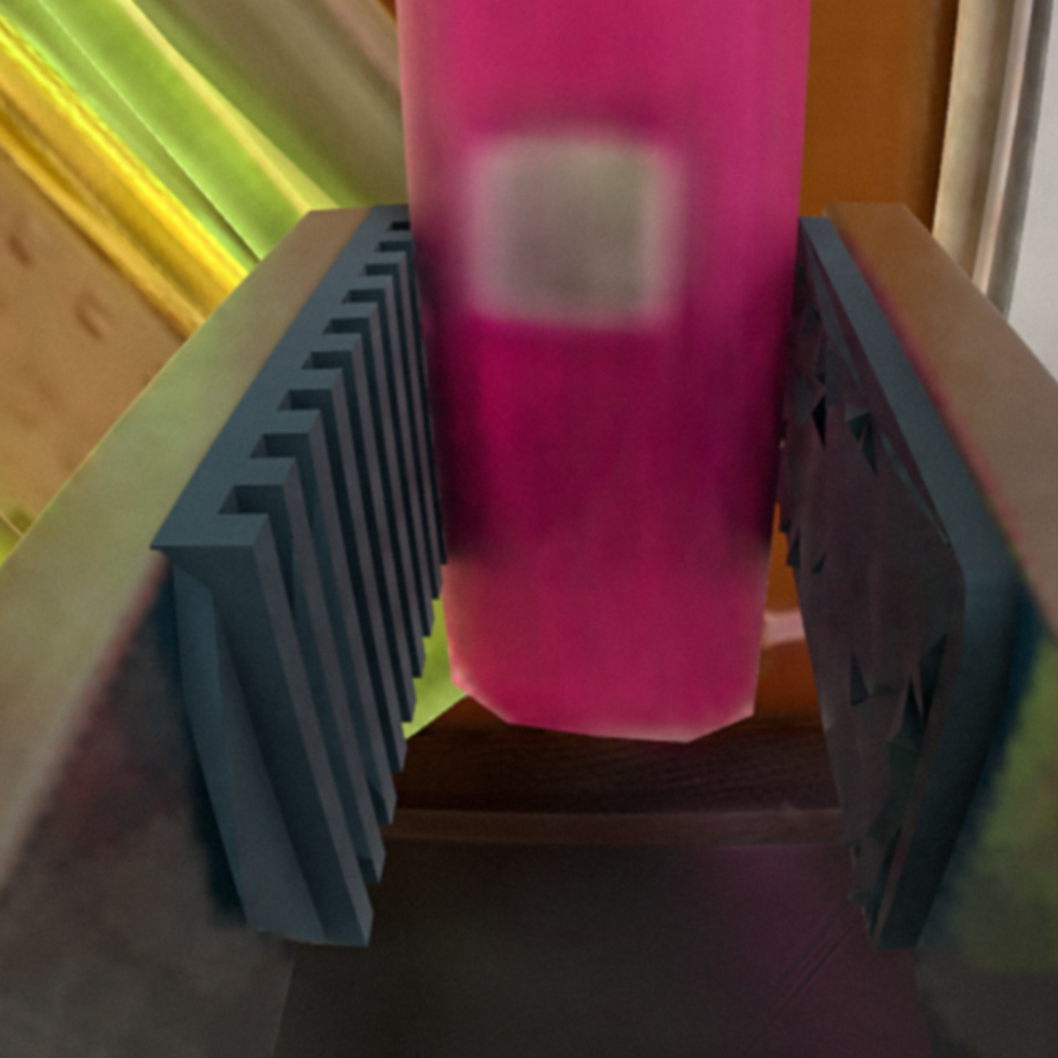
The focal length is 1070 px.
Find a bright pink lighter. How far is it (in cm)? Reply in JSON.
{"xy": [560, 82], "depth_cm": 5.4}
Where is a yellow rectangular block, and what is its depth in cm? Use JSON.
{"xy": [205, 277], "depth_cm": 11.6}
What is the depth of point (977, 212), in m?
0.159
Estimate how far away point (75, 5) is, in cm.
8.3
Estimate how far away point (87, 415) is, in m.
0.122
